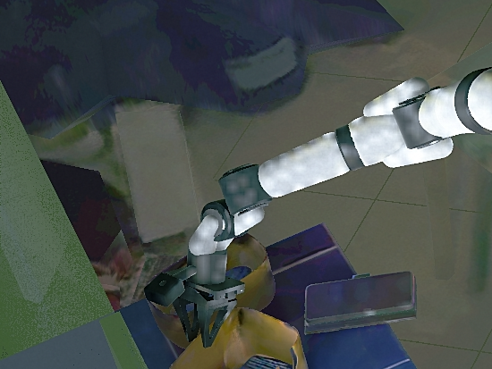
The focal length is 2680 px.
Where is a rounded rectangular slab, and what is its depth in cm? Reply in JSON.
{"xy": [329, 301], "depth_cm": 399.5}
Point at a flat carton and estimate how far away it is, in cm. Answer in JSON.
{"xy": [165, 207], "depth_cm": 546.4}
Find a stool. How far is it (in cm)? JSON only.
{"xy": [489, 151], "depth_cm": 470.2}
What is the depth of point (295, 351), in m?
3.826
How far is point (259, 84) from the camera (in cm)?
567.7
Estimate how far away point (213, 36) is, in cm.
569.4
